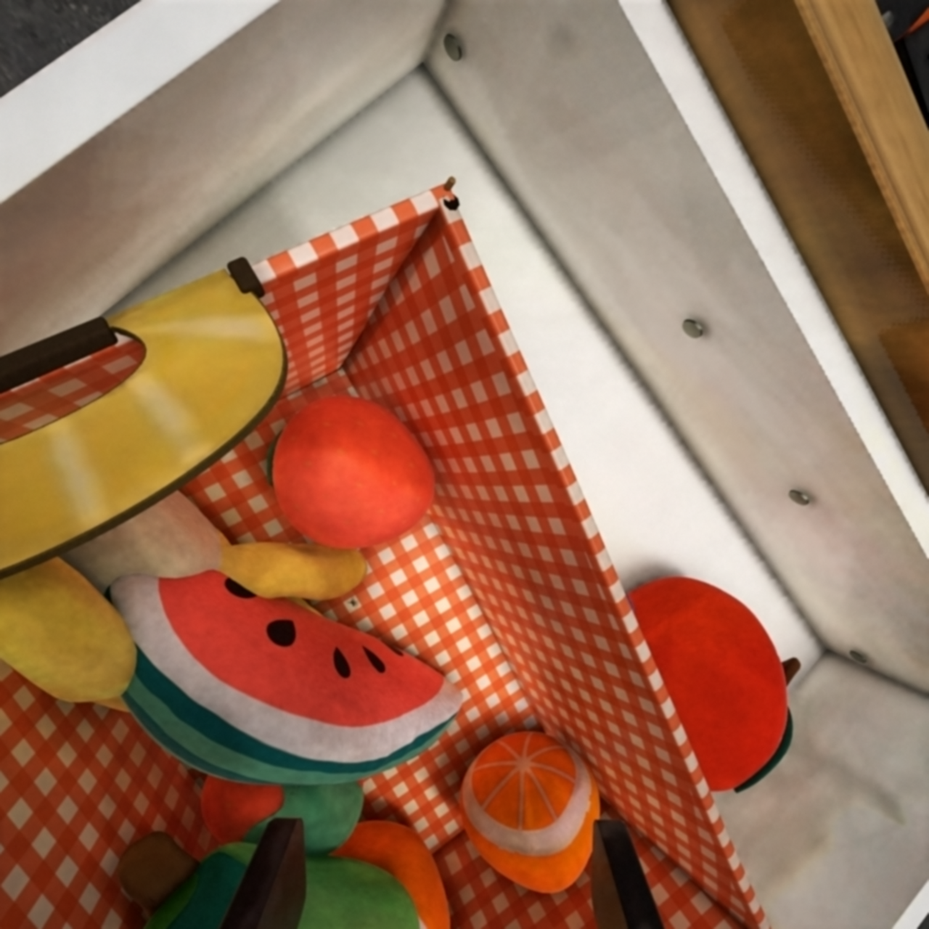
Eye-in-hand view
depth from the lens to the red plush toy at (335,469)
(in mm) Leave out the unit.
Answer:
159
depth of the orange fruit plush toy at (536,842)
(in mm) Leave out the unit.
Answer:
202
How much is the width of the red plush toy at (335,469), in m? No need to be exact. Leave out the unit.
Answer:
0.05
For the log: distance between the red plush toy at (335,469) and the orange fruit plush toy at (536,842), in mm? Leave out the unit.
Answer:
158
